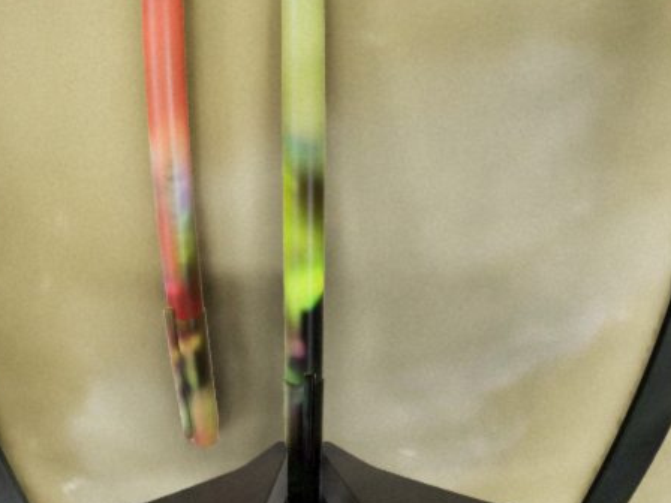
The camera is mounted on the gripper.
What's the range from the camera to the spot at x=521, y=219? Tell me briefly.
Approximately 113mm.
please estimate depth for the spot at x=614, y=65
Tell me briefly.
The camera is 100mm from the spot at x=614, y=65.
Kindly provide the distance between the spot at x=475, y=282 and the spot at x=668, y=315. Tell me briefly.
Looks like 67mm.
